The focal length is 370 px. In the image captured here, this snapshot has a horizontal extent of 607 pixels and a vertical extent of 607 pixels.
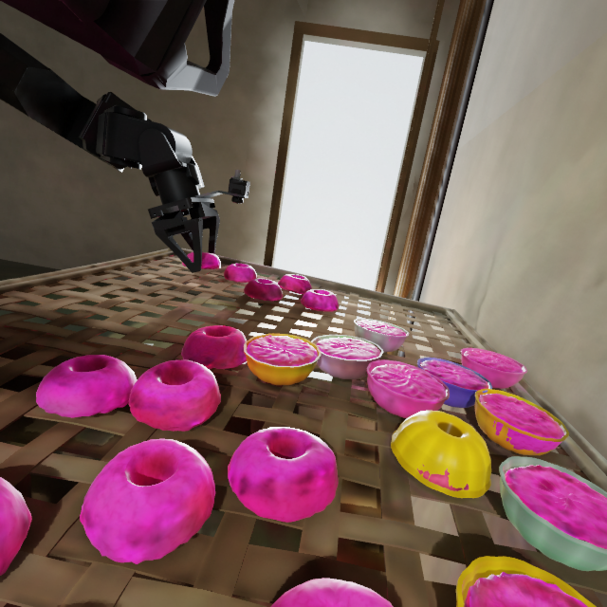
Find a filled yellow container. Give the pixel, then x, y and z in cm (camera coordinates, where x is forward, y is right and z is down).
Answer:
(487, 426), at (27.3, 13.6, 9.1)

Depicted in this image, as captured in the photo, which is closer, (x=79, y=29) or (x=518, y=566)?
(x=79, y=29)

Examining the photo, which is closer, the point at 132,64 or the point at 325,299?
the point at 132,64

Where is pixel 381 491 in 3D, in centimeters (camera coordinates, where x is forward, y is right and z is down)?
(21.1, 4.5, 10.7)

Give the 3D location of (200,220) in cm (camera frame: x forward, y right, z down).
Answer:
(52.0, -14.5, -11.7)

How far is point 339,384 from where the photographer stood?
1.075 feet

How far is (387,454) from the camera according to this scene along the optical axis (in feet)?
0.80

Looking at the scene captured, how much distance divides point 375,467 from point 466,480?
52 millimetres

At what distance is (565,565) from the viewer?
0.18 m

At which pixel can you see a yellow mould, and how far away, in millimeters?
[469, 460], 216 millimeters

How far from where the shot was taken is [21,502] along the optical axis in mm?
155

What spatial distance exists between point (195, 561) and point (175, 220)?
441 millimetres

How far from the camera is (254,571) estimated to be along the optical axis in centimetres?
15.7

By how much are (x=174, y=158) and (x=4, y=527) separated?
18.33 inches

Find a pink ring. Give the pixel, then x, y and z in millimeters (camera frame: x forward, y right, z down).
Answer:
[167, 482], at (159, -58, 77)

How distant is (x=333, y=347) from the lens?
33.3cm

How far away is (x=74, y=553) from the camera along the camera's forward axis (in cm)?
15.2

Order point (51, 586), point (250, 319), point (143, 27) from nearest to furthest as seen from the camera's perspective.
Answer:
point (143, 27) → point (51, 586) → point (250, 319)

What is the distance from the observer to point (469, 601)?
0.433 feet

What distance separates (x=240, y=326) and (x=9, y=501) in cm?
28.8
